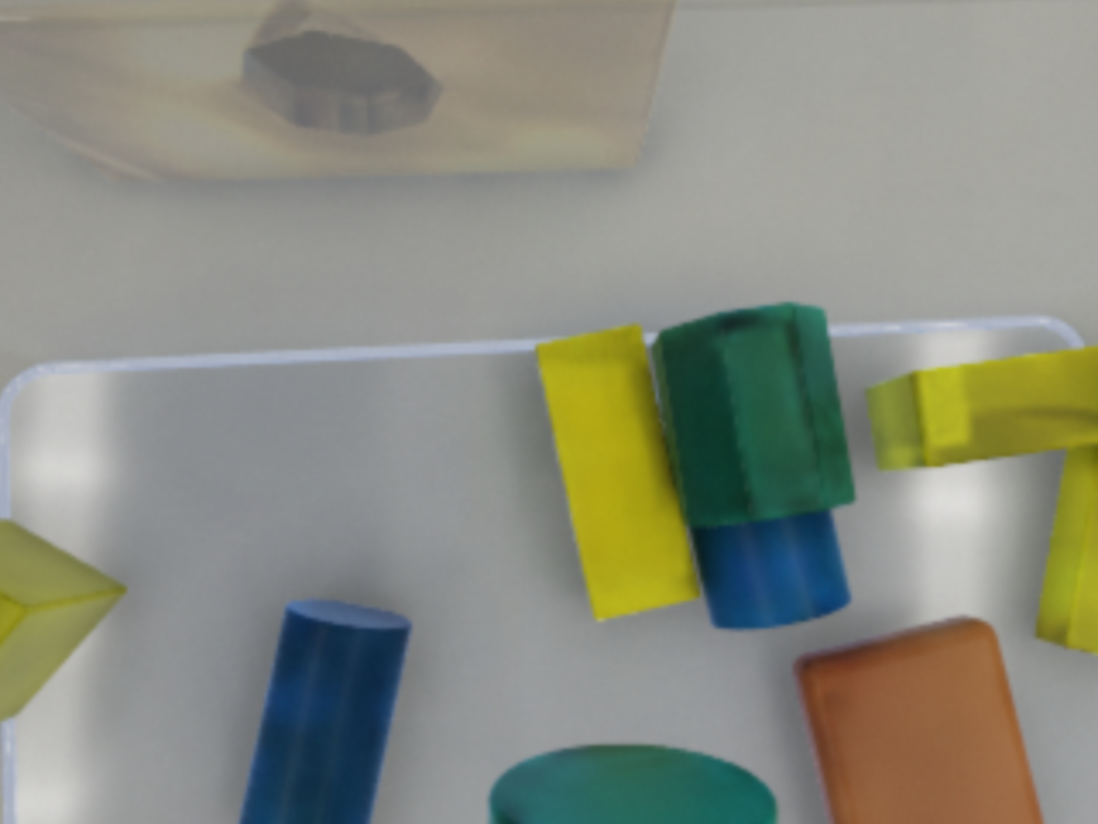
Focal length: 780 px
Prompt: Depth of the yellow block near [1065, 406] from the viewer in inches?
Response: approx. 7.1in

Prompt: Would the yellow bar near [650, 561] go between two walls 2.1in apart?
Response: yes

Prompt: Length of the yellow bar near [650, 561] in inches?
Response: approx. 2.6in

